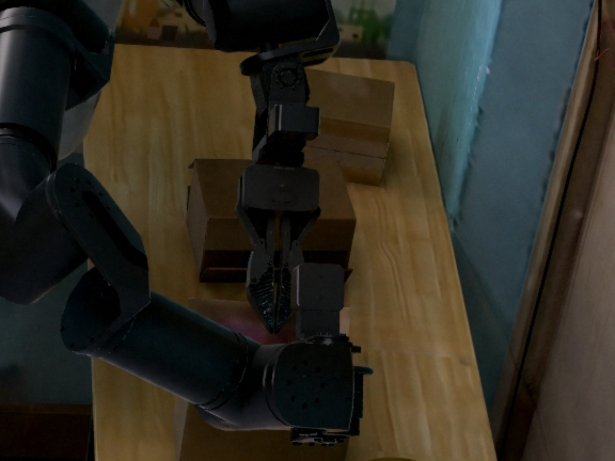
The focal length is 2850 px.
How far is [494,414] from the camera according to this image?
3.617m

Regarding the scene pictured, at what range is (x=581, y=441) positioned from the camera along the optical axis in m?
3.354

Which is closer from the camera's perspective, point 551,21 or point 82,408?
point 551,21

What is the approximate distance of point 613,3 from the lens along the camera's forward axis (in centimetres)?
323.3

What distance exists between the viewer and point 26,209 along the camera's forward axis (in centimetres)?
245.4

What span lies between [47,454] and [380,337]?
94.8 centimetres

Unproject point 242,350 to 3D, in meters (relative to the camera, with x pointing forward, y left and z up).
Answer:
(2.558, 0.058, -0.108)

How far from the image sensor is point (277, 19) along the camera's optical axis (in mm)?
2999

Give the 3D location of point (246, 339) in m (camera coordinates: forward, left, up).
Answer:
(2.573, 0.055, -0.099)

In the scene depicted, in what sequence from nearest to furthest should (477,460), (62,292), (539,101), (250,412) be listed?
1. (250,412)
2. (477,460)
3. (539,101)
4. (62,292)

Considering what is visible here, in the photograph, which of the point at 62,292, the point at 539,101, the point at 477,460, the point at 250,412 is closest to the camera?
the point at 250,412

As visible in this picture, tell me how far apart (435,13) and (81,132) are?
0.814 metres

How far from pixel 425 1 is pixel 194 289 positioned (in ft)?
2.058

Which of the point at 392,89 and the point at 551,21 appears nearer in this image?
the point at 551,21

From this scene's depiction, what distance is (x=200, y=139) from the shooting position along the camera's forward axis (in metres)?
3.542

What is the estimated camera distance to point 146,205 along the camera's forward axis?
3412 mm

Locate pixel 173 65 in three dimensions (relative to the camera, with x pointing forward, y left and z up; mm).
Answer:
(3670, 173, 213)

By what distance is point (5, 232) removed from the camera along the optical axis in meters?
2.463

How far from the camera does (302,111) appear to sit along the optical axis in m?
2.882

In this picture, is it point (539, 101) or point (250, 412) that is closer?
point (250, 412)

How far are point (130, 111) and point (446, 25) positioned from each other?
411mm

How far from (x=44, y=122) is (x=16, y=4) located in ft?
0.537

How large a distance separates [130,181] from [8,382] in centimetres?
65.9
